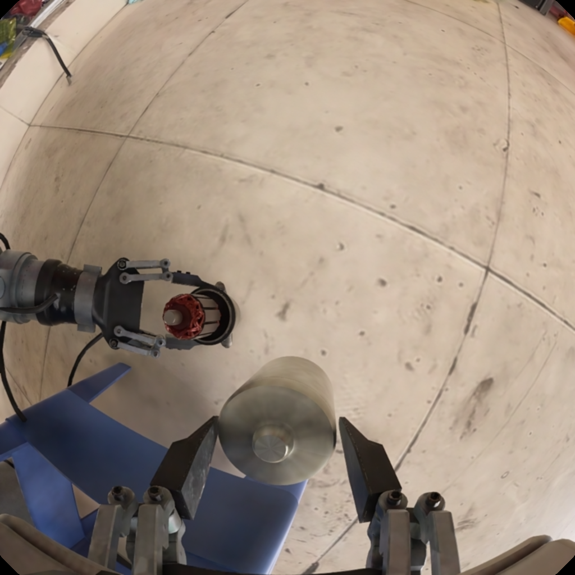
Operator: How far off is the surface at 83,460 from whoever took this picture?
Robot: about 13.6 cm
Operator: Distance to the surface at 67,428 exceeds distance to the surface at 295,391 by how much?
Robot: about 4.7 cm
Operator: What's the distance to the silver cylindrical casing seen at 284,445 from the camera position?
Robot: about 10.3 cm
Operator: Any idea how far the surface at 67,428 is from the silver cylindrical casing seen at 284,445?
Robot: about 20.8 cm
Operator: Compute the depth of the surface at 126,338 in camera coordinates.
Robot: about 23.5 cm
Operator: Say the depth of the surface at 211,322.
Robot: about 23.5 cm
